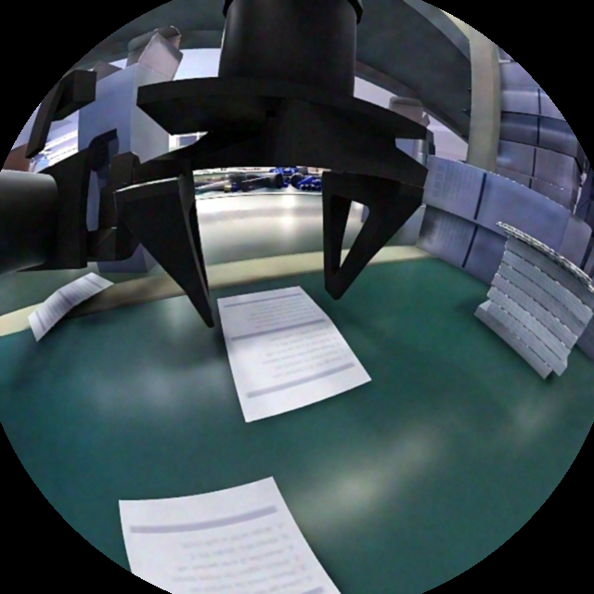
How far is the white leaflet at pixel [284, 371] from me, looking through this camera? A rough figure will do.
Approximately 9 cm.
How far is the point at [57, 231] from me, looking through this camera? A rough figure will do.
Approximately 7 cm.
How far is the point at [261, 134] from me, looking through this camera? A rough figure will do.
Approximately 6 cm.
How far is the point at [349, 374] from me, looking through this camera? A rough figure will do.
Approximately 9 cm.
How far is the point at [215, 138] from me, looking through this camera? A rough figure will do.
Approximately 8 cm.
